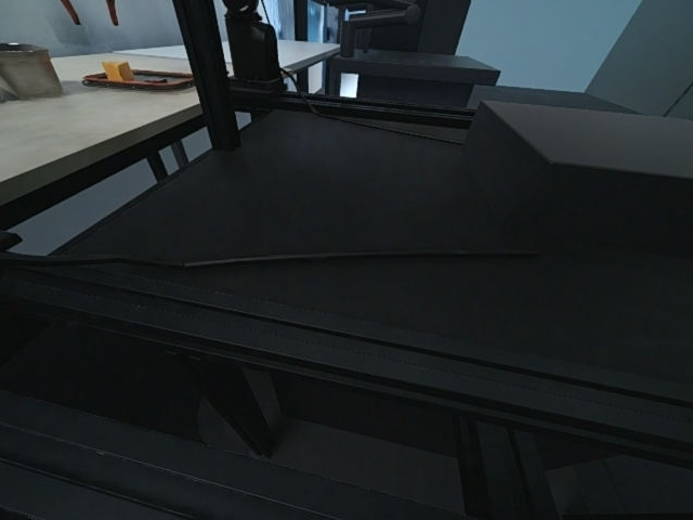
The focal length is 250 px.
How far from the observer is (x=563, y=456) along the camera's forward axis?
0.402 meters

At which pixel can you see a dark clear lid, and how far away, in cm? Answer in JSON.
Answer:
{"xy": [142, 83], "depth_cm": 46.8}

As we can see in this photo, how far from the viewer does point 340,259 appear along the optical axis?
20.1 centimetres

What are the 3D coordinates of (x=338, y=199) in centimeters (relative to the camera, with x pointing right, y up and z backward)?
(-1.1, 6.6, -27.2)

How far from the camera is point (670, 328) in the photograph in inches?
7.34

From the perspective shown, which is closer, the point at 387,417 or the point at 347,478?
the point at 387,417

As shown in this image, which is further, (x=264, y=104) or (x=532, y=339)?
(x=264, y=104)

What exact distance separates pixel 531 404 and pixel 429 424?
346 millimetres

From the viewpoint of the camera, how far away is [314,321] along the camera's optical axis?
5.59 inches

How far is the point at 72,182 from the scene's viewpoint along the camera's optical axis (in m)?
0.332

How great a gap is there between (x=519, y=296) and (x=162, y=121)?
52.4 cm

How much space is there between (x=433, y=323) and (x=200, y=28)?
1.210 ft

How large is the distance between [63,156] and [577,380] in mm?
485

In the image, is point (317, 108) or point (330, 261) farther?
point (317, 108)

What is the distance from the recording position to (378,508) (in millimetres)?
90

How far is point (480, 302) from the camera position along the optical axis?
0.186 meters

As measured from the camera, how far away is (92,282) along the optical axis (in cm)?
14.5

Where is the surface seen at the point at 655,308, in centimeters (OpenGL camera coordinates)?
(22.4, -3.5, -19.9)
